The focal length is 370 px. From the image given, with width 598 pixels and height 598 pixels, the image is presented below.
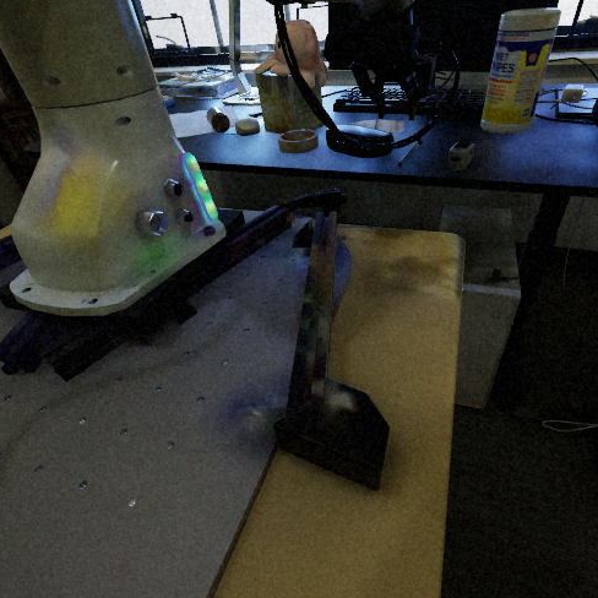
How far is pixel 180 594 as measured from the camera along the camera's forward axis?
19.3 cm

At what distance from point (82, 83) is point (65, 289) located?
0.559 feet

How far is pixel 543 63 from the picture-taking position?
28.56 inches

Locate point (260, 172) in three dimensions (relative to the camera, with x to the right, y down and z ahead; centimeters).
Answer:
(-7.9, -27.1, 81.6)

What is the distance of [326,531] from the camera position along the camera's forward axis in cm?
21.4

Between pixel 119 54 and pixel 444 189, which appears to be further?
pixel 444 189

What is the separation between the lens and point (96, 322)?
34.8 cm

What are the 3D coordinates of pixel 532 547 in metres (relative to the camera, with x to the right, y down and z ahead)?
(0.540, 0.573, 0.788)

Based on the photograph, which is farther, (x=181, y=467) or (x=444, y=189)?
(x=444, y=189)

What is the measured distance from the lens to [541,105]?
949 millimetres

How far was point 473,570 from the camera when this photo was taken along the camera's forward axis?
772 millimetres

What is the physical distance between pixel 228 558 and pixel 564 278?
1.714m

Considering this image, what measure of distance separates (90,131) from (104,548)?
31.4 cm

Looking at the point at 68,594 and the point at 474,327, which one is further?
the point at 474,327

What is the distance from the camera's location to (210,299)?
1.293 feet

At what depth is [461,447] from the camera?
99.3cm

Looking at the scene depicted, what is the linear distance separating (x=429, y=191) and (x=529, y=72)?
2.850ft
